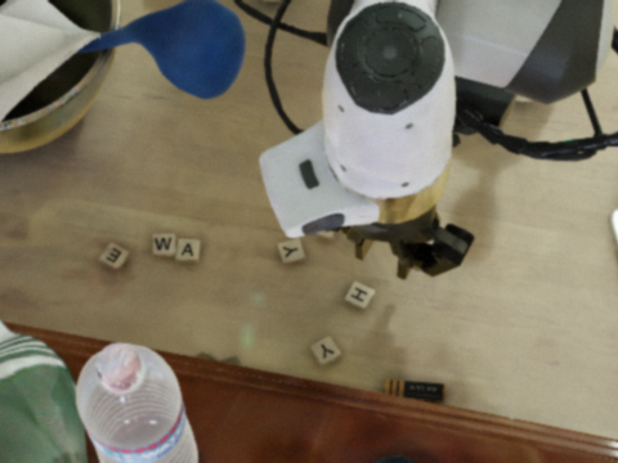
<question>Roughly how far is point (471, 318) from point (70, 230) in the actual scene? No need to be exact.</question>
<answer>1 ft</answer>
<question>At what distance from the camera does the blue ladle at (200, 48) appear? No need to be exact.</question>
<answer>5 ft</answer>
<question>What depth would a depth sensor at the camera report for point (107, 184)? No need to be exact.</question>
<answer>5 ft</answer>
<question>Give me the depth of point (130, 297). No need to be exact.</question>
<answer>5 ft</answer>
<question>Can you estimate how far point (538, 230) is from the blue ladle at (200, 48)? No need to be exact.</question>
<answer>1 ft</answer>
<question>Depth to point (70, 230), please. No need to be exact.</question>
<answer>5 ft</answer>
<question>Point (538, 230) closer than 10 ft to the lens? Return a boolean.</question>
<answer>true</answer>
